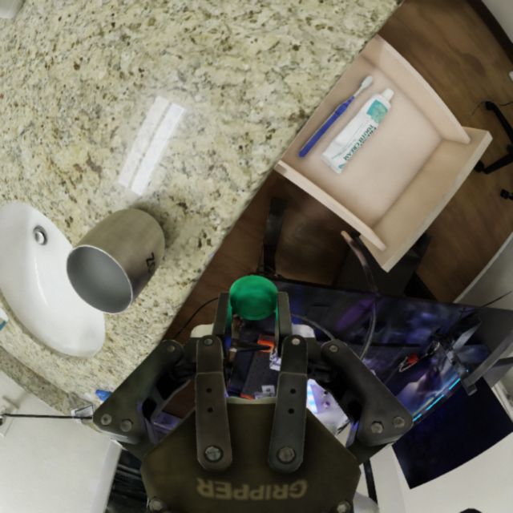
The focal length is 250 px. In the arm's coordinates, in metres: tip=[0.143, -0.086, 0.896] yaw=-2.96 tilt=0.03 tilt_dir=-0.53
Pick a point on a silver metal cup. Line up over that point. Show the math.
Silver metal cup: pixel (111, 248)
Going straight down, the gripper lands at: (260, 149)
Error right in the picture ≈ -0.124 m
Error up in the picture ≈ 0.018 m (measured parallel to the ground, though from here the point appears below the landing spot)
Picture right, in the arm's axes = (cos(yaw), sin(yaw)) = (cos(-2.96), sin(-2.96)) = (-0.984, -0.181)
Picture up, in the arm's axes = (-sin(yaw), cos(yaw)) = (0.181, -0.984)
Move = error right · picture right + error up · picture up = -0.124 · (-0.984, -0.181) + 0.018 · (0.181, -0.984) = (0.125, 0.005) m
Goal = tip + move = (0.143, -0.086) + (0.125, 0.005) = (0.268, -0.081) m
Length of the move = √(0.125² + 0.005²) = 0.125 m
Lined up before the move (within 0.02 m)? 0.125 ≥ 0.02, so no
